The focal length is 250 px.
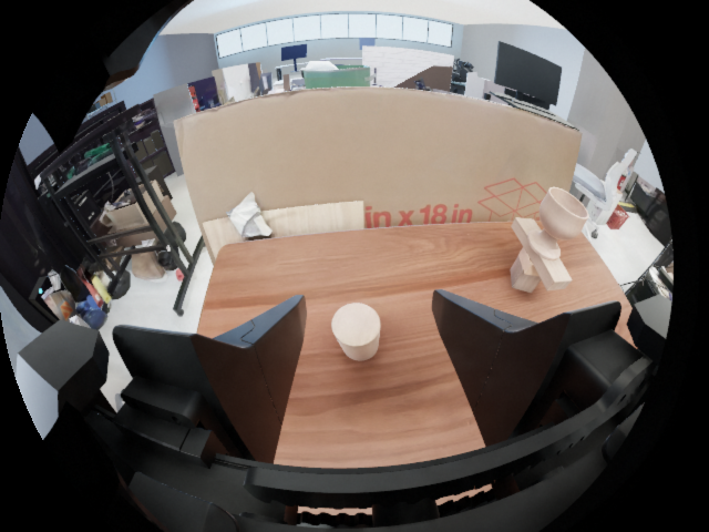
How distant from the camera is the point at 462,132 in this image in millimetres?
254

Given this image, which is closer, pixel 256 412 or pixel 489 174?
pixel 256 412

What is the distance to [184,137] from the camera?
0.217 metres

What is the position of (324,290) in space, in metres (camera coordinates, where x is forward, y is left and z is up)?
(0.243, 0.030, -0.025)

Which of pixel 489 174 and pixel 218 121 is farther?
pixel 489 174

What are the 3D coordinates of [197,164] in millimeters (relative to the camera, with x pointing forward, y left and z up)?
(241, 191, 124)

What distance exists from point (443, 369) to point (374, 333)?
0.288 feet

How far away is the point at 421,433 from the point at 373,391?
52 mm

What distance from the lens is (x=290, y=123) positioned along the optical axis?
23.4 cm

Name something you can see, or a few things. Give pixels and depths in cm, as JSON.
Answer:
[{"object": "wooden rectangular block", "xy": [555, 269], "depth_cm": 17.9}, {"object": "wooden cube", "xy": [528, 285], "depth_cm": 22.7}, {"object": "wooden cylinder", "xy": [351, 323], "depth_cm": 15.3}, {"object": "wooden cup", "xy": [554, 218], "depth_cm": 15.9}, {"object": "cardboard backdrop", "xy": [470, 169], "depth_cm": 28.4}]

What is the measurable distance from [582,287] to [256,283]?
16.44 inches

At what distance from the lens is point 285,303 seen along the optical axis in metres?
0.095

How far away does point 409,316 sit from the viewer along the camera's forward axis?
0.731ft

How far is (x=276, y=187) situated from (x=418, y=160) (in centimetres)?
17.5

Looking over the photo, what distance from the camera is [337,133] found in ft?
0.812

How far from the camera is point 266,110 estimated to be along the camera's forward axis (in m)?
0.220

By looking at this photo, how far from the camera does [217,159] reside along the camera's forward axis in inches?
9.55
